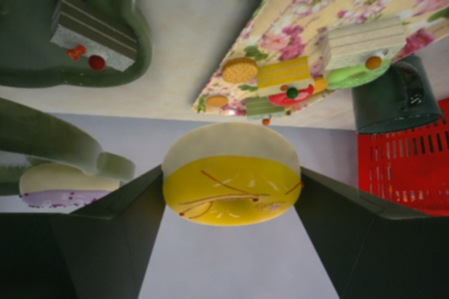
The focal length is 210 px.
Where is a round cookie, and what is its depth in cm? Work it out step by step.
Position in the image: (237, 68)
Edge pixels: (222, 75), (256, 66)
Apparent size = √((256 - 222)² + (75 - 66)²) = 35 px
Actual size ≈ 4.6 cm
Depth = focal length · actual size / apparent size = 210 · 4.6 / 35 = 27.6 cm
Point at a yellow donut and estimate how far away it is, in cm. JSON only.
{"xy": [268, 183], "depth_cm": 7.7}
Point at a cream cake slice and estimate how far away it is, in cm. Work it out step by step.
Position in the image: (372, 47)
Edge pixels: (358, 24), (368, 69)
Apparent size = √((368 - 358)² + (69 - 24)²) = 46 px
Actual size ≈ 4.8 cm
Depth = focal length · actual size / apparent size = 210 · 4.8 / 46 = 21.9 cm
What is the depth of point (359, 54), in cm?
21.6
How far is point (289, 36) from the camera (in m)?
0.23
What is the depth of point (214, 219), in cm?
10.9
